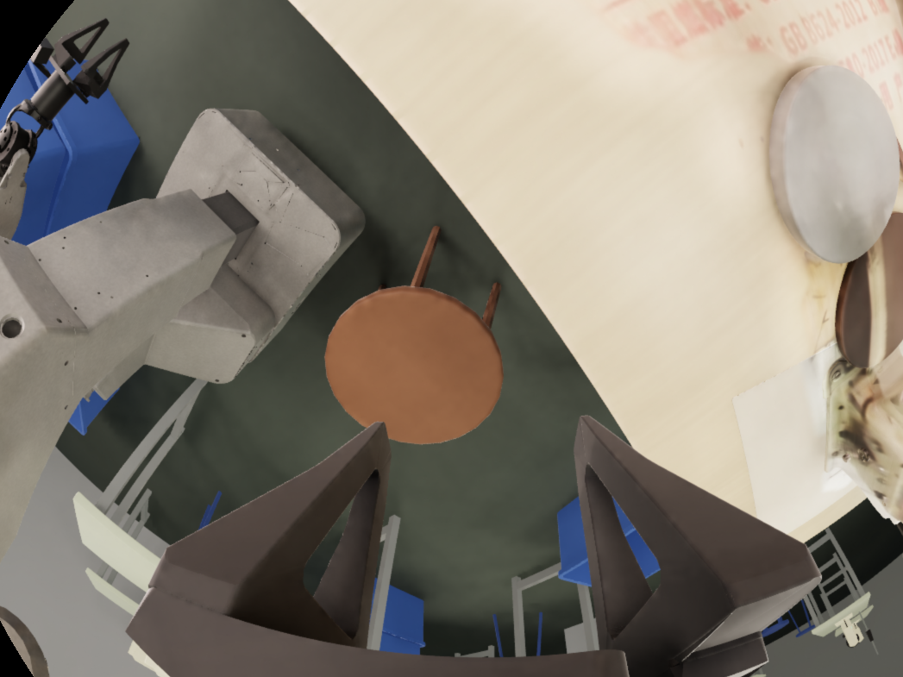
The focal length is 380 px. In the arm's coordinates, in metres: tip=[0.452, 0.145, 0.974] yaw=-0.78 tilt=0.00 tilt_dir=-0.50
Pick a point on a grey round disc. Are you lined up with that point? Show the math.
Grey round disc: pixel (846, 126)
Where the gripper would land: (485, 182)
Error right in the picture ≈ 0.308 m
Error up in the picture ≈ 0.160 m
Picture right, in the arm's axes = (cos(yaw), sin(yaw)) = (cos(-0.78), sin(-0.78)) = (0.711, -0.703)
Picture up, in the arm's axes = (-sin(yaw), cos(yaw)) = (0.703, 0.711)
Move = error right × picture right + error up × picture up = 0.308 × (0.711, -0.703) + 0.160 × (0.703, 0.711) = (0.331, -0.103) m
Goal = tip + move = (0.452, 0.145) + (0.331, -0.103) = (0.783, 0.042) m
Distance to move = √(0.331² + (-0.103)²) = 0.347 m
Lined up (within 0.02 m)? 0.347 ≥ 0.02, so no
